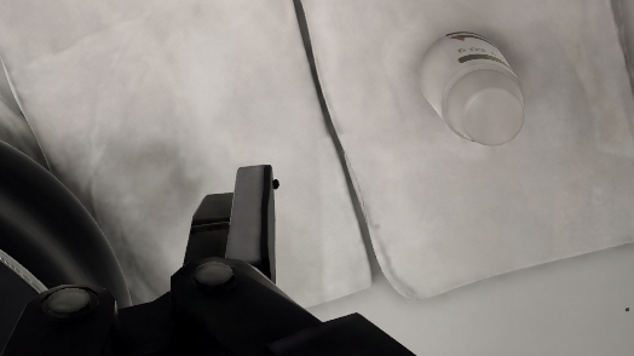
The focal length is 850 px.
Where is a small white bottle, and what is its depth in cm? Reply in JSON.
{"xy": [466, 74], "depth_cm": 36.9}
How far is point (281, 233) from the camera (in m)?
0.454
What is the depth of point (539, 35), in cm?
41.3
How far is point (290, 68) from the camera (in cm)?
41.8
